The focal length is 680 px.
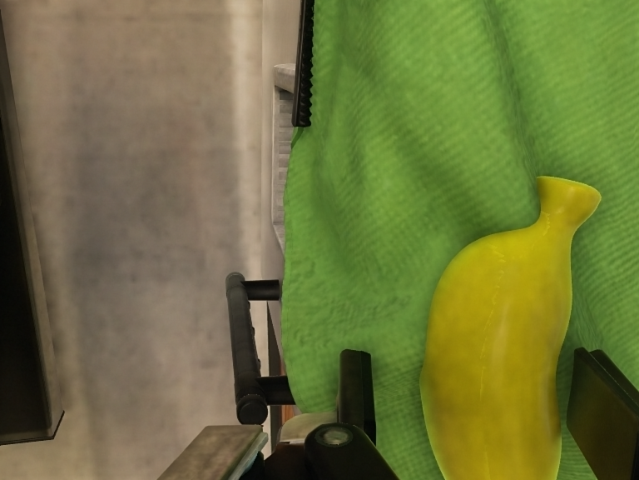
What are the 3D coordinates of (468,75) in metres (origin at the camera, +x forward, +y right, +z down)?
(0.144, 0.032, -0.035)

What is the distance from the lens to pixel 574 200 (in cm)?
15.0

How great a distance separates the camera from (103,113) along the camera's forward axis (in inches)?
27.47

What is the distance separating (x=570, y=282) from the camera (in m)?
0.149

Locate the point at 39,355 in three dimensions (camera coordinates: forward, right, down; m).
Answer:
(0.696, -0.288, 0.119)

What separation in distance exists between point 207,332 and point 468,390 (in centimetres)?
65.5

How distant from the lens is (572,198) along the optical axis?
0.150 metres

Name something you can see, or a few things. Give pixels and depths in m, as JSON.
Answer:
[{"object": "yellow toy", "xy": [498, 392], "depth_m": 0.143}]

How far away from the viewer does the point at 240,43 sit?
0.701m

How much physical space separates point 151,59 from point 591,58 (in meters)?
0.598

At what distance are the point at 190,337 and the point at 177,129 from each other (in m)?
0.236

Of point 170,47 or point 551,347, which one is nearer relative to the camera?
point 551,347

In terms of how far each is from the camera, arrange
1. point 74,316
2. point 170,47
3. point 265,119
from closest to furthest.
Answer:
point 265,119, point 170,47, point 74,316

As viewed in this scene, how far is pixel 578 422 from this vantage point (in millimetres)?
158

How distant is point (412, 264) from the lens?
0.538 feet

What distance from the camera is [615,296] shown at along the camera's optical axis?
0.587 ft

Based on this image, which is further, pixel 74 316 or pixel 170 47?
pixel 74 316
